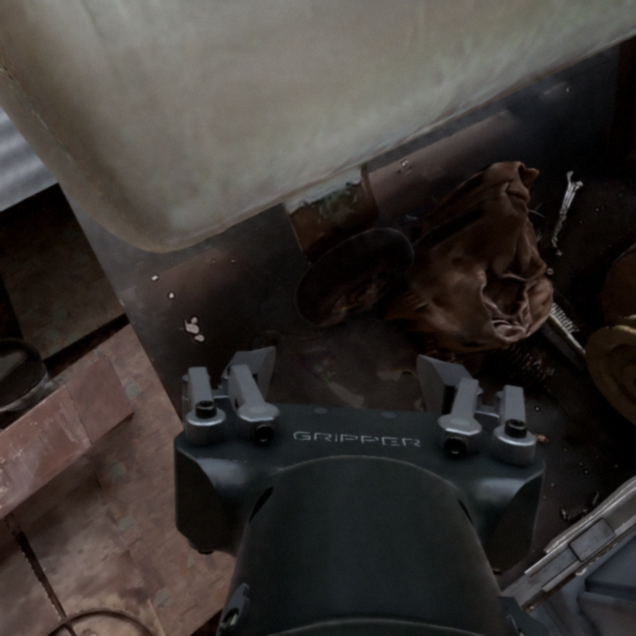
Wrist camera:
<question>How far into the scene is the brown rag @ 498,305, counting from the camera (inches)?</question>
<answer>15.8</answer>
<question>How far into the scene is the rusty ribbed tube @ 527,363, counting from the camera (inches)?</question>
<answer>17.0</answer>
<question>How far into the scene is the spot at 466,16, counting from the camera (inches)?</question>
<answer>9.5</answer>
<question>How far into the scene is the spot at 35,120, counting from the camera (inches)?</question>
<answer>7.8</answer>
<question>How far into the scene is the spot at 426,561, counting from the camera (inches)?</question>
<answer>2.7</answer>
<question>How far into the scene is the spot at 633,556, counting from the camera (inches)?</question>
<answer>27.3</answer>
